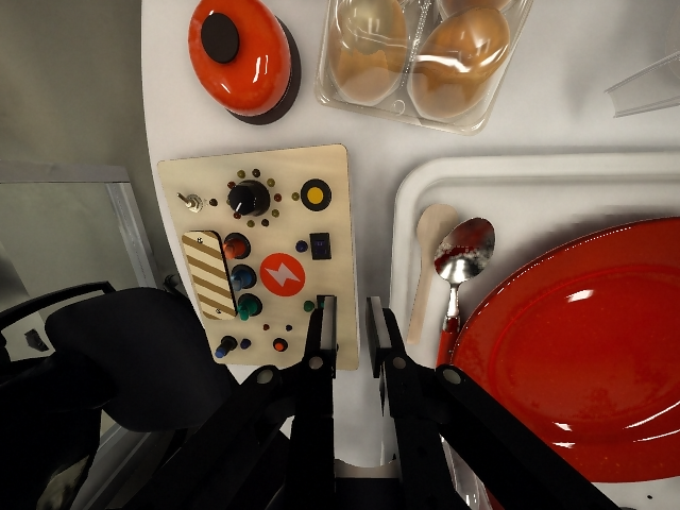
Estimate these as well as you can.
the wooden spoon at (429, 241) distance from viewpoint: 18.7 cm
the red bell at (233, 32) distance from viewpoint: 12.8 cm
the steel spoon at (478, 234) distance from viewpoint: 16.6 cm
the wooden busy board at (268, 262) distance from viewpoint: 18.9 cm
point (309, 153) distance from viewpoint: 15.8 cm
point (368, 386) distance from viewpoint: 25.4 cm
spatial distance the wooden spoon at (429, 241) to the wooden busy board at (268, 262): 13.5 cm
